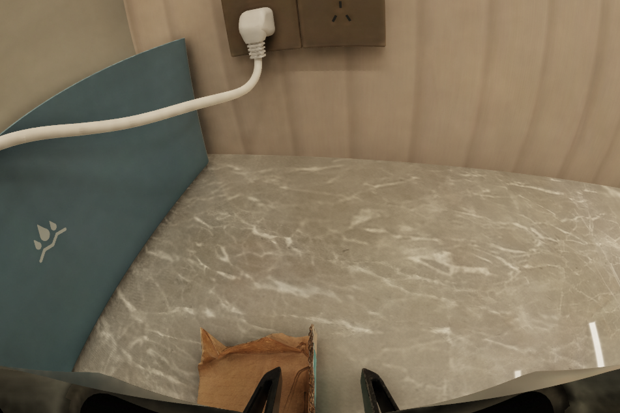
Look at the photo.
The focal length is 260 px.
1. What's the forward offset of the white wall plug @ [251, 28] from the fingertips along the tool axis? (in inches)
roughly 5.9 in
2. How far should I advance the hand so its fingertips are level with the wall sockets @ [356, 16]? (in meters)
roughly 0.147 m
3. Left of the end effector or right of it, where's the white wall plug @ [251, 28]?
left
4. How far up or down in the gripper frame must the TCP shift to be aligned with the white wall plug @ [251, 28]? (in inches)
up: 9.1 in
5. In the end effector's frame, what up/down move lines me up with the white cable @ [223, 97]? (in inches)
up: 6.0 in
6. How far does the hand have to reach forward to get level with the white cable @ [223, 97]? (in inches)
roughly 4.4 in
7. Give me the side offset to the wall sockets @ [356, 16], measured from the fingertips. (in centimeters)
right: 3.7 cm
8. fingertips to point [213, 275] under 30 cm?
yep
